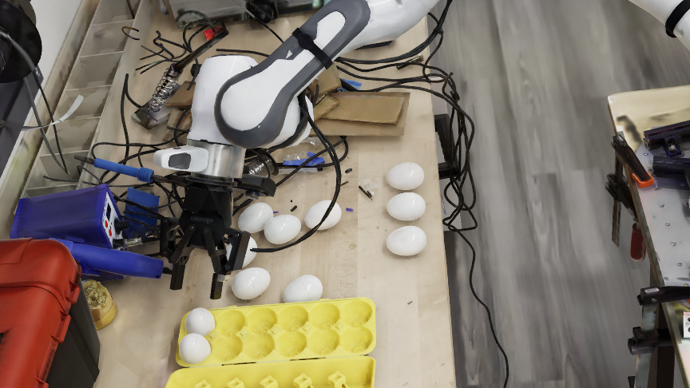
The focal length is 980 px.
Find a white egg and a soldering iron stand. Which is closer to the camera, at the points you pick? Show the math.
White egg: pixel (249, 279), depth ≈ 150.0 cm
Soldering iron stand: pixel (157, 113), depth ≈ 193.8 cm
Comparison: 150.0 < 193.8
Closer to the camera: white egg
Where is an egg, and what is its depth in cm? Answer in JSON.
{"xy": [201, 318], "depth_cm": 143.0}
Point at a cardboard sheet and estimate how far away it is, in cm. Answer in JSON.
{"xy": [373, 112], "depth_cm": 177.2}
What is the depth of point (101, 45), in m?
2.18
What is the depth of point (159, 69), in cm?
208.5
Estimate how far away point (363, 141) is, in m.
1.77
